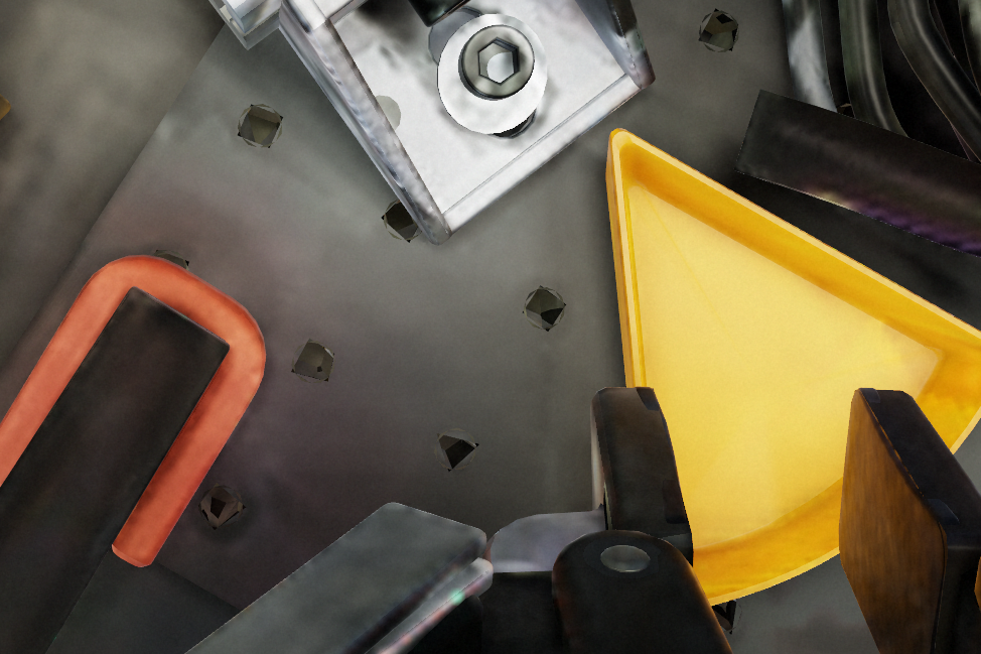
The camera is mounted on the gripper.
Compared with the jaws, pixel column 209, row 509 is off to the left.
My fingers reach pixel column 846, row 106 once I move 3 centimetres to the right, 3 centimetres up and 7 centimetres forward.
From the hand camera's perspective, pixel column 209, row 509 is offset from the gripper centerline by 3 centimetres down.
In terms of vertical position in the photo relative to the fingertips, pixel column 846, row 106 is further up.
